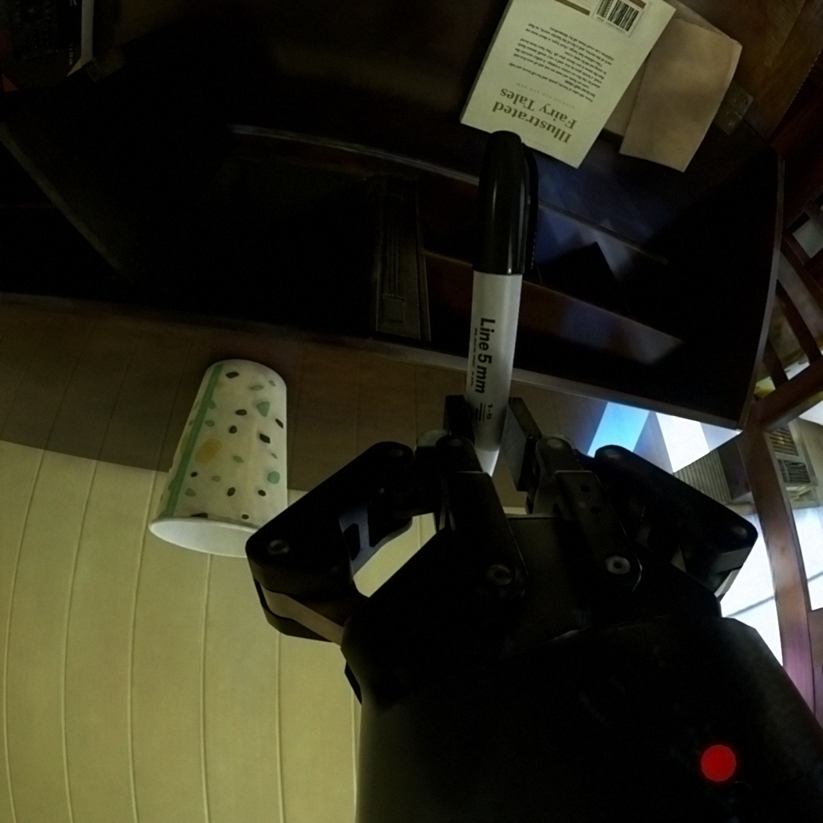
side offset from the gripper to the patterned paper coffee cup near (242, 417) - 13 centimetres to the left.
fingertip plane to the patterned paper coffee cup - 5 centimetres.
